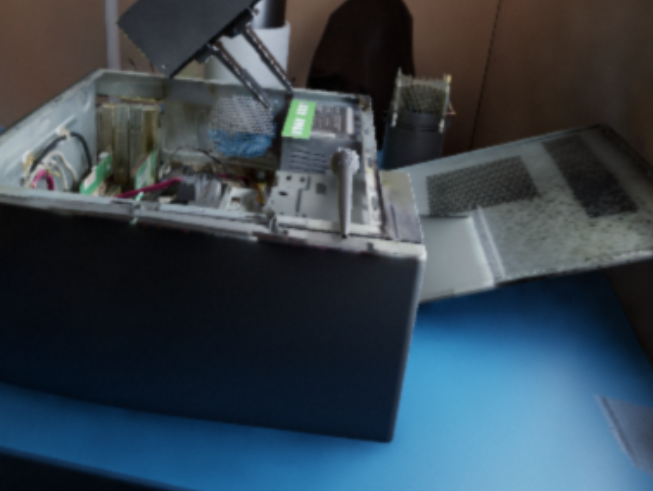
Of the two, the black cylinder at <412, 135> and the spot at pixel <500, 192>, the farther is the black cylinder at <412, 135>.
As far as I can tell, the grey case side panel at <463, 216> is 795 millimeters from the camera.
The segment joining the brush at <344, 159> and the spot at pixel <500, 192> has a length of 313 millimeters.
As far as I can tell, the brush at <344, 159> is 584 millimeters from the camera.
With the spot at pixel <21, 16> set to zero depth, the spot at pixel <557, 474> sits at -1480 millimeters.
